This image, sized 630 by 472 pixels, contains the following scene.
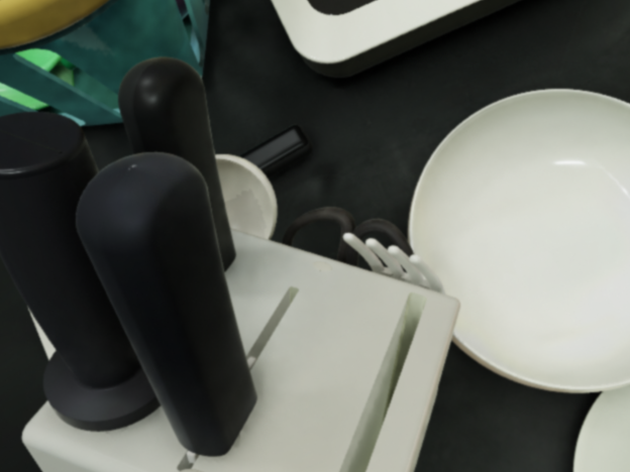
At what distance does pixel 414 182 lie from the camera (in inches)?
9.59

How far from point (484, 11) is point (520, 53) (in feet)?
0.097

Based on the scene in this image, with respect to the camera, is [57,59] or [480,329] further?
[57,59]

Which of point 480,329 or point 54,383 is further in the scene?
point 480,329

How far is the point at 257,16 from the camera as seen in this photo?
285 mm

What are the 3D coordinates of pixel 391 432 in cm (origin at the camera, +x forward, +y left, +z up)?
(10.2, -1.5, -3.7)

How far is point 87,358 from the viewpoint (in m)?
0.095

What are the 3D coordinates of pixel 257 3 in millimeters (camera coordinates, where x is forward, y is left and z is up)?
(288, 28, 120)

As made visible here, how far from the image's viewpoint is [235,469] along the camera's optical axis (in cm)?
9.8

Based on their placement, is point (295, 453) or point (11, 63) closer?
point (295, 453)

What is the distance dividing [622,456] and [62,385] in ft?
0.629

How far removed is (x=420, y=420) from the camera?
104 mm

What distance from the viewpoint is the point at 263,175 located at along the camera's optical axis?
15.6 centimetres

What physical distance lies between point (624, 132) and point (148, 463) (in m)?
0.209

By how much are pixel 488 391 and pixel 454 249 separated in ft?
0.195

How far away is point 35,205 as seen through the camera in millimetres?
73

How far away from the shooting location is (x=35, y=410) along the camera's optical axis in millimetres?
249
